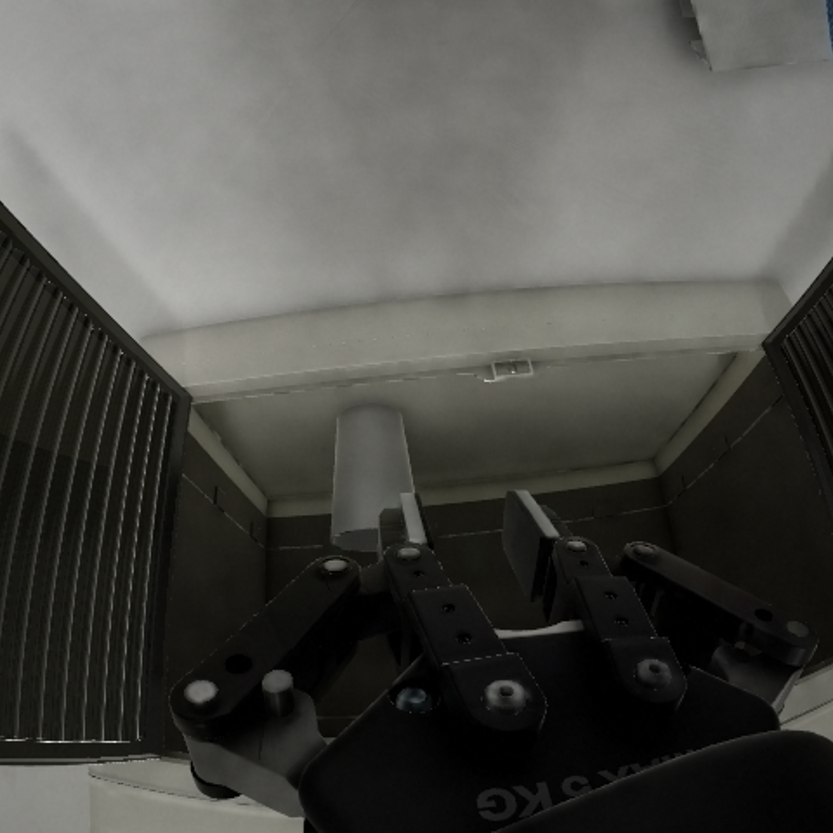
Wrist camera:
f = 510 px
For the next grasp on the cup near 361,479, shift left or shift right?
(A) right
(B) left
(B) left

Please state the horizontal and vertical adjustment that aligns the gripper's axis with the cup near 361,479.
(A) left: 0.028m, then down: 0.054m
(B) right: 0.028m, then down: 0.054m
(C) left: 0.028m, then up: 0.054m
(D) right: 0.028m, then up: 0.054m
(A) left: 0.028m, then down: 0.054m

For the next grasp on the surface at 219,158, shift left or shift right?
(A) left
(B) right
(A) left

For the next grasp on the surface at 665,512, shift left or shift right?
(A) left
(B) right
(B) right

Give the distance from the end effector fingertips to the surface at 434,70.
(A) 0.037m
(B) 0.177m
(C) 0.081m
(B) 0.177m

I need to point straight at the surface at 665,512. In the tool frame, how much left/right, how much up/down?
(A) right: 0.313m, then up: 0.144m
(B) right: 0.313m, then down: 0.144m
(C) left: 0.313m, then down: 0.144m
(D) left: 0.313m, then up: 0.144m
(B) right: 0.313m, then down: 0.144m

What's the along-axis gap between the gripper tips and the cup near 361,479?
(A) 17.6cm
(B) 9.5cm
(A) 17.6cm

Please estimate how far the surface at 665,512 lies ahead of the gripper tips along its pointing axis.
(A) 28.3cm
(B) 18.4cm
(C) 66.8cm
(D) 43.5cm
(A) 28.3cm

